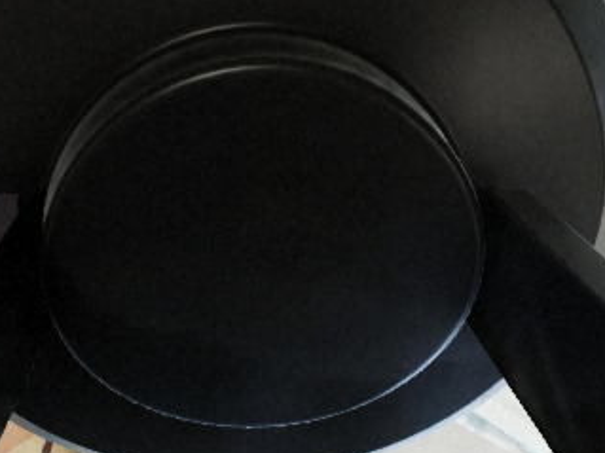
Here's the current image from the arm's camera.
Taking the surface at column 230, row 198 as the closer one, how much farther is the surface at column 44, row 370, in cm? Format: JSON
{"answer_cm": 2.8}
Say the depth of the surface at column 238, row 317. Report lengths in cm. Format: JSON
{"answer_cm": 9.1}
I want to know how far the surface at column 44, row 370 is from the surface at column 230, row 198. Report lengths in cm. Format: JSON
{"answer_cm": 5.6}
Compute the depth of the surface at column 6, row 243 in camera coordinates. Report lengths in cm. Format: JSON
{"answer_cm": 7.1}
